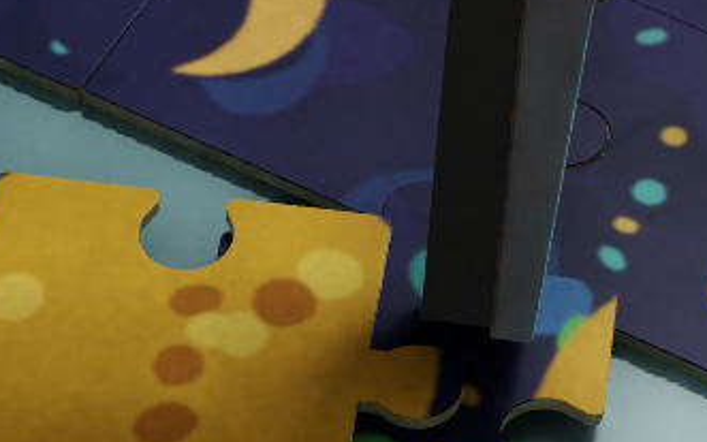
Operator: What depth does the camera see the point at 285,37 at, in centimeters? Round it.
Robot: 58 centimeters
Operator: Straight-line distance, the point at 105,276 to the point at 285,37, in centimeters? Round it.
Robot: 4 centimeters
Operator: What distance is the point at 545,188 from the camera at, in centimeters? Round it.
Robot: 52 centimeters
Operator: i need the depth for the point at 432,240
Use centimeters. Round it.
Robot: 53 centimeters
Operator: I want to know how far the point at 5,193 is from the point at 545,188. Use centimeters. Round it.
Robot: 7 centimeters
